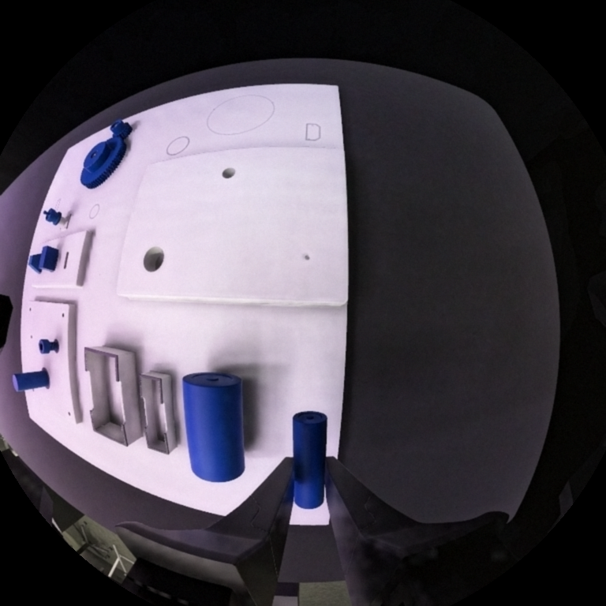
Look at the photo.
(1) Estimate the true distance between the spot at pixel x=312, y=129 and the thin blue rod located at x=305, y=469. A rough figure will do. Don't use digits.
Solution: Nine inches
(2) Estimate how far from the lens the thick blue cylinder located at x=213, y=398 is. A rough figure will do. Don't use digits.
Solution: Four inches
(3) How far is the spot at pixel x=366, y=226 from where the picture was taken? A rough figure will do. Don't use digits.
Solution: Six inches
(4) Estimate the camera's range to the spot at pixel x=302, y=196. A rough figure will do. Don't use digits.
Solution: Five inches
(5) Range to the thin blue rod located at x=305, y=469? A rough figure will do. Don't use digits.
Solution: Three inches
